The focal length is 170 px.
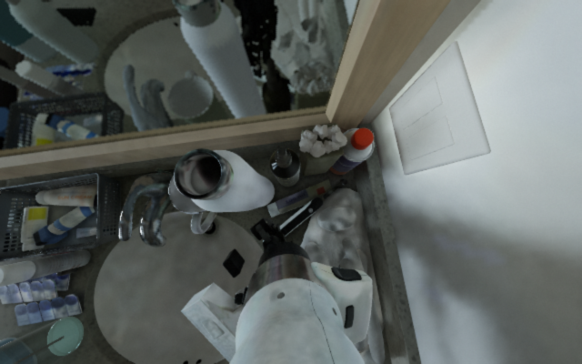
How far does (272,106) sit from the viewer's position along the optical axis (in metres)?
0.246

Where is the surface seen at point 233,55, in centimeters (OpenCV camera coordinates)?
(-5.5, -11.9, 16.1)

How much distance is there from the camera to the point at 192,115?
24.3cm

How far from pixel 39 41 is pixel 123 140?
0.186m

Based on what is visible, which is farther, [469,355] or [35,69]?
[469,355]

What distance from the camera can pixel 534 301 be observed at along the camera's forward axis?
0.430ft

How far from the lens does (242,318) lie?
0.426 feet

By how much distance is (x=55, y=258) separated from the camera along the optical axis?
0.344 metres

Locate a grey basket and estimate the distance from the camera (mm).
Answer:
(98, 217), 352 mm

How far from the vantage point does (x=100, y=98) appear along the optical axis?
19.2 cm

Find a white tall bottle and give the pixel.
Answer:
[231,181]

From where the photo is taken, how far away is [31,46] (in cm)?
13.2

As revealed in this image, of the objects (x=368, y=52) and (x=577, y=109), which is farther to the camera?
(x=368, y=52)

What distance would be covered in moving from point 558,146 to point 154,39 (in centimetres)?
29.9

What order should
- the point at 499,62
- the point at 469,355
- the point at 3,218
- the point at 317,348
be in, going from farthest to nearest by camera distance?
the point at 3,218, the point at 469,355, the point at 499,62, the point at 317,348

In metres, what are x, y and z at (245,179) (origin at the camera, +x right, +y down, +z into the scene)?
(-0.050, -0.003, 0.189)

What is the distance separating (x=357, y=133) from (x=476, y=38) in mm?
136

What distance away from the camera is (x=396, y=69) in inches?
7.28

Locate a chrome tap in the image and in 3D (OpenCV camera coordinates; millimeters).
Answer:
[147,187], at (-268, 9, 320)

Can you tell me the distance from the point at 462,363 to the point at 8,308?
0.865 meters
